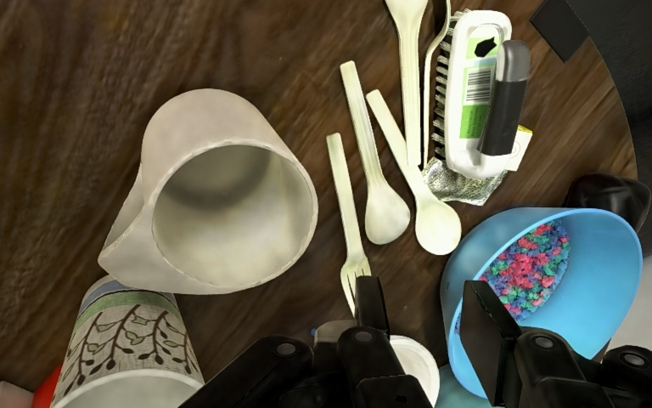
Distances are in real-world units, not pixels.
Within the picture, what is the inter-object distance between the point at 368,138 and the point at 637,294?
1.192 meters

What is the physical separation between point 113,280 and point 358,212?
0.570 feet

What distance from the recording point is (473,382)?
42.4 cm

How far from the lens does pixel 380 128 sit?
1.206 feet

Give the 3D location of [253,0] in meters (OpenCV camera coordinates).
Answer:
(-0.042, -0.117, 0.305)

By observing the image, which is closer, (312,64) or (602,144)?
(312,64)

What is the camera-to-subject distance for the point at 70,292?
0.344 m

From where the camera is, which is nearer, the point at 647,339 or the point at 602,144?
the point at 602,144

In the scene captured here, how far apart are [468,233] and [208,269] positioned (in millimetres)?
236

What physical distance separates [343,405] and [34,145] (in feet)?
0.843

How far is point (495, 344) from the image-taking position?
0.138 meters

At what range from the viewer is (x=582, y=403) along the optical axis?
0.317 feet

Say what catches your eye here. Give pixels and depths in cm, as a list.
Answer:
- white cup [229,199]: 34.1 cm
- blue bowl [616,257]: 43.1 cm
- white scrub brush [495,107]: 31.4 cm
- cream spoon [408,17]: 33.2 cm

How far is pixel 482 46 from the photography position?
0.334 metres

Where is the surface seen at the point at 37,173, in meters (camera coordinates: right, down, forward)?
(-0.167, -0.017, 0.306)

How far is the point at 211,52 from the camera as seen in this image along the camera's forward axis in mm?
309

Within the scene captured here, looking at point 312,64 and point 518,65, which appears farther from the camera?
point 312,64

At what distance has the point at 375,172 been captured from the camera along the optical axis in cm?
37.8
